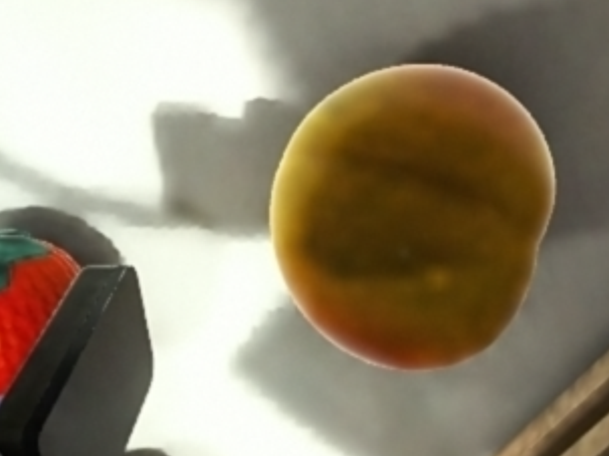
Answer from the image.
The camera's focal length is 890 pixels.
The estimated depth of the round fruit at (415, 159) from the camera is 154mm.
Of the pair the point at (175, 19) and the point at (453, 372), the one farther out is the point at (453, 372).
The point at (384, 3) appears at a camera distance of 190mm.
